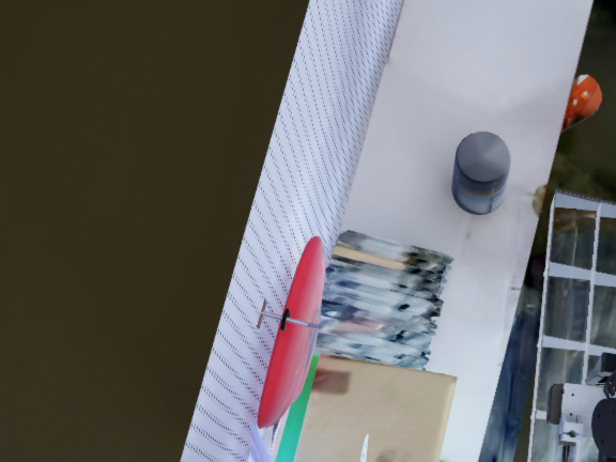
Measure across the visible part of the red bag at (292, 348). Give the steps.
Physical size ≈ 19.5 cm
Edge pixels: (274, 424), (320, 238)
Size in the image = √((320 - 274)² + (424 - 238)²) = 192 px
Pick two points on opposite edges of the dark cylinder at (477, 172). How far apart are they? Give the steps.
Physical size ≈ 6.6 cm
Edge pixels: (453, 169), (508, 176)
Size in the image = √((508 - 453)² + (176 - 169)²) = 55 px
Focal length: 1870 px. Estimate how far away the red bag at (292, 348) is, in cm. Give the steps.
Depth = focal length × physical size / size in the image = 1870 × 19.5 / 192 = 189.9 cm
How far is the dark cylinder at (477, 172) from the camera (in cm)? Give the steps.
Depth = focal length × physical size / size in the image = 1870 × 6.6 / 55 = 224.4 cm
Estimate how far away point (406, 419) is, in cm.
211.7
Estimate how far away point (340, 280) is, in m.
2.28
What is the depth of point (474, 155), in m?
2.19
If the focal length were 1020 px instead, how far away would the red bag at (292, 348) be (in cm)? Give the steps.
Depth = focal length × physical size / size in the image = 1020 × 19.5 / 192 = 103.6 cm
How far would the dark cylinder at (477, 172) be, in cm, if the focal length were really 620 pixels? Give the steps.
Depth = focal length × physical size / size in the image = 620 × 6.6 / 55 = 74.4 cm
